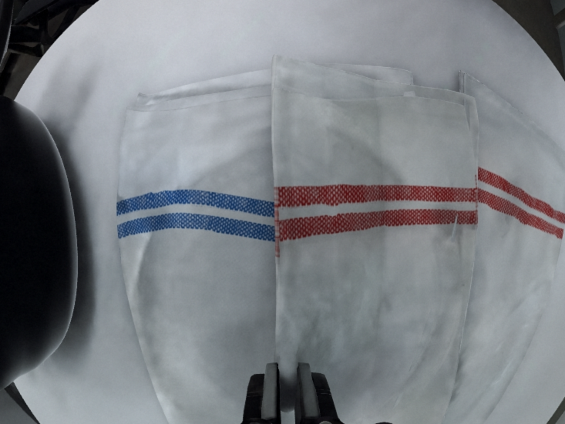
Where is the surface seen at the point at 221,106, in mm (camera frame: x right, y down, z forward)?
(-37, -65, 147)

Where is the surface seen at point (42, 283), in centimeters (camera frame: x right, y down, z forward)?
(-14.2, 4.2, 10.1)

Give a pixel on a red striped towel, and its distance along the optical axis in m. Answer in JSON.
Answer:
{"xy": [383, 176], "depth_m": 0.142}

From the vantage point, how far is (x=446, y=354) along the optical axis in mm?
143

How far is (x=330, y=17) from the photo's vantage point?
0.475ft

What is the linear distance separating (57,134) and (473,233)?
33.0 centimetres

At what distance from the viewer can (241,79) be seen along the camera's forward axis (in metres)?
0.145

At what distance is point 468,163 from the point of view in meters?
0.138

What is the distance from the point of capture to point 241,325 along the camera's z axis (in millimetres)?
152

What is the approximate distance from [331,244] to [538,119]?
0.230m

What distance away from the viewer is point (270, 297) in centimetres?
15.0

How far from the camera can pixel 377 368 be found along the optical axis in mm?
146

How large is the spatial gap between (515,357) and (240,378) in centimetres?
25.0

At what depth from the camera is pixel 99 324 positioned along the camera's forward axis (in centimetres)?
16.0

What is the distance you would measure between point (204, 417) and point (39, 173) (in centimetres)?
21.5
